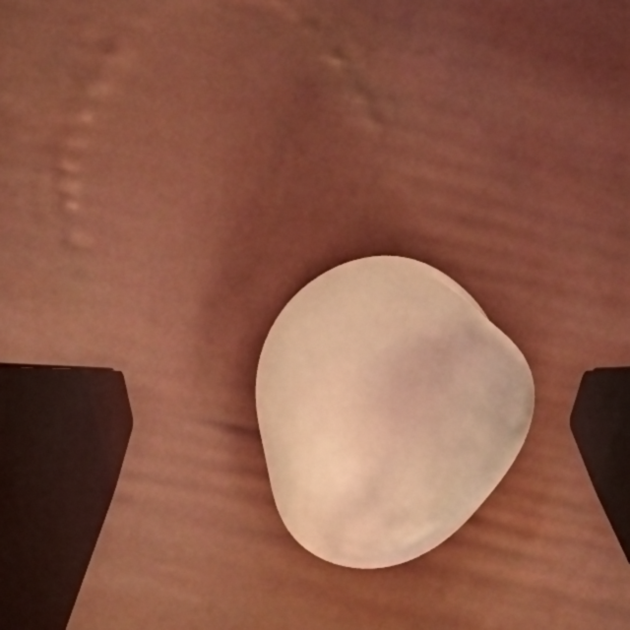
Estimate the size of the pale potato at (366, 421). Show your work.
Real size ≈ 4.5 cm
Endpoints: (278, 510), (480, 308)
Apparent size = sqrt((480 - 278)^2 + (510 - 308)^2) = 286 px
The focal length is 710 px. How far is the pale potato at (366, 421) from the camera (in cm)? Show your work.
Distance from the camera = focal length * real size / apparent size = 710 * 4.5 / 286 = 11.2 cm
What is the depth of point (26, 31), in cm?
12.8
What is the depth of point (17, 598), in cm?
7.4
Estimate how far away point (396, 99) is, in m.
0.130
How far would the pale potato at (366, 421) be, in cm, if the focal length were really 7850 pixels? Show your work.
Distance from the camera = focal length * real size / apparent size = 7850 * 4.5 / 286 = 123.5 cm
